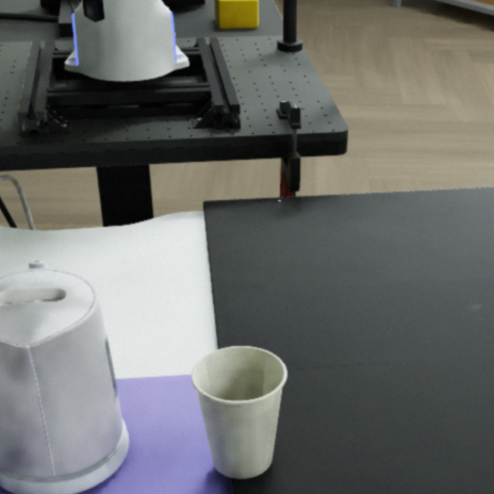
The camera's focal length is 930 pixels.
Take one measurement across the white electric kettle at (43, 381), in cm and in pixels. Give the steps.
Physical span ≈ 19.6 cm
Edge pixels: (21, 270), (63, 475)
Span in the image = √((63 - 21)² + (475 - 270)²) = 209 px
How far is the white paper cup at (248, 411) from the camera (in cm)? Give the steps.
Physical span ≈ 12.5 cm
Edge pixels: (231, 347), (264, 471)
Span in the image = √((264 - 231)² + (471 - 347)²) = 128 px
Distance from the camera = focal length · physical span / span in the image = 930 · 12.5 / 128 = 90.8 cm
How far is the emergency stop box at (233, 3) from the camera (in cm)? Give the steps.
Physical span ≈ 8.5 cm
Edge pixels: (215, 3), (258, 3)
Span in the image = 258 - 215 = 43 px
Distance from the camera = focal length · physical span / span in the image = 930 · 8.5 / 43 = 183.8 cm
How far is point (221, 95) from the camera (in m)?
1.437
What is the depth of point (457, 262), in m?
1.263
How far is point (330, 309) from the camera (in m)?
1.158
